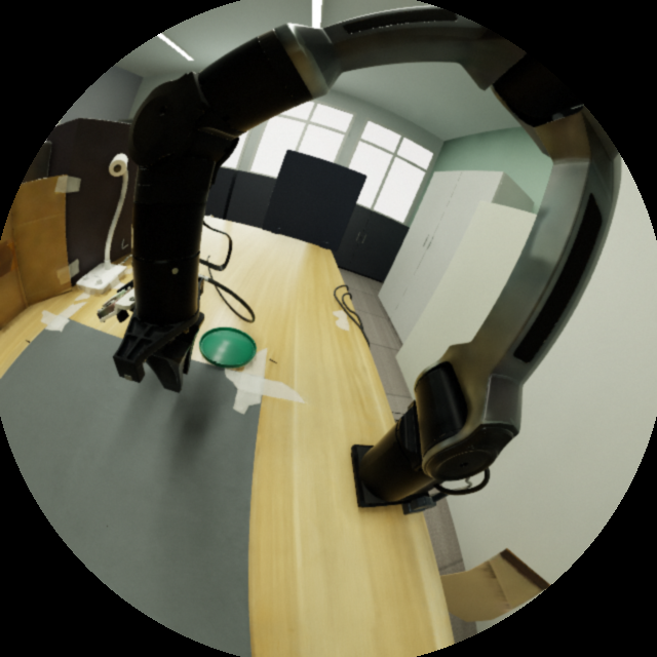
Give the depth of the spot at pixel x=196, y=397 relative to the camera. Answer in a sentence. The camera is separated from the spot at pixel x=196, y=397 by 242 millimeters.
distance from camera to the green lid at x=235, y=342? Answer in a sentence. The scene depth at the green lid at x=235, y=342 is 342 millimeters.
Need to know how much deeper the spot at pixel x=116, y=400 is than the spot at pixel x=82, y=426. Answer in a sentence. The offset in depth of the spot at pixel x=116, y=400 relative to the spot at pixel x=82, y=426 is 48 millimeters.
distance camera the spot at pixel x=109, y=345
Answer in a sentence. The range from the camera to the spot at pixel x=109, y=345 is 231 millimeters.
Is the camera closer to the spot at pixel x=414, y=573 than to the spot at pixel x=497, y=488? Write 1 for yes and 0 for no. 1
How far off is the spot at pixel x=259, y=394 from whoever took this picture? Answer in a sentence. In camera coordinates, the spot at pixel x=259, y=394 has a depth of 285 millimeters.
